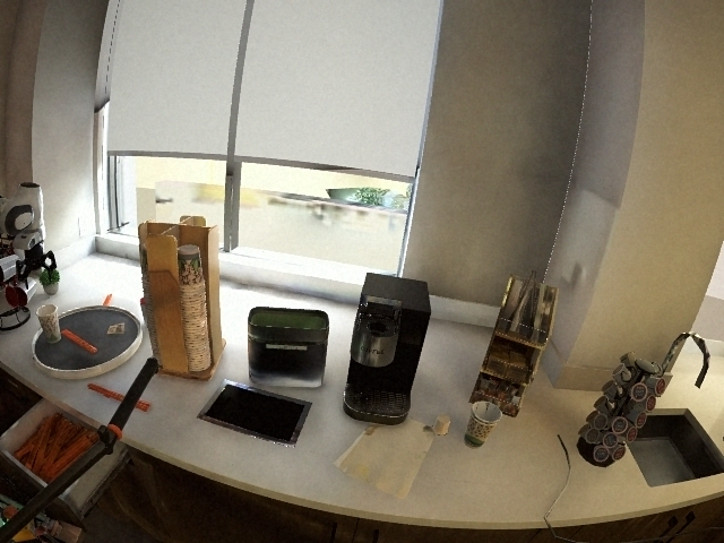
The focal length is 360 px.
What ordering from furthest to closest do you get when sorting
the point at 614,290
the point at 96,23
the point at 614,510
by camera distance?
the point at 96,23 → the point at 614,290 → the point at 614,510

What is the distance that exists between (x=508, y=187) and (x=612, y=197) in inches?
18.85

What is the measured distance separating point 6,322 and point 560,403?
7.326ft

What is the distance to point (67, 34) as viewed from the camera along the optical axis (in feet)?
3.598

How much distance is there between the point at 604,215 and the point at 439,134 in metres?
0.724

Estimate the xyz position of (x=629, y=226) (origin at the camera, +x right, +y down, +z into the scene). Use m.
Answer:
(0.900, -0.150, 0.967)

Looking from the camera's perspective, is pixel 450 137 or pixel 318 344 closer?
pixel 318 344

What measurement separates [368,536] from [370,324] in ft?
1.877

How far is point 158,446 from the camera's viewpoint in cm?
73.5

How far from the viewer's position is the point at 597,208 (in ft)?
3.612

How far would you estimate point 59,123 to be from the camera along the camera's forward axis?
4.192 ft

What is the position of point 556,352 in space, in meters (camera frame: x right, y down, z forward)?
(0.760, 0.317, 1.239)

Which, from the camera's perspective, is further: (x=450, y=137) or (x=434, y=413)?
(x=450, y=137)

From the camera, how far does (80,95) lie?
136.1 cm

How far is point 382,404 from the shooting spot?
0.987 meters

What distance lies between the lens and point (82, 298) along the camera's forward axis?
128.6 centimetres

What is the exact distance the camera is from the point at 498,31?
1.178m

